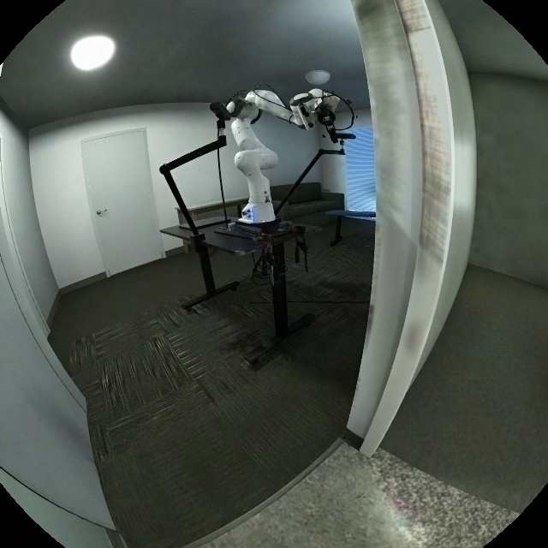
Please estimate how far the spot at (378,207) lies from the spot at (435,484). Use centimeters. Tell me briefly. Somewhere around 108.0 cm.
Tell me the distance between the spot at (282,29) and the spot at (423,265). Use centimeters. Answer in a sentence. The distance is about 237.2 cm.
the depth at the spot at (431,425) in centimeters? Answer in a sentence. The depth is 78.7 cm.
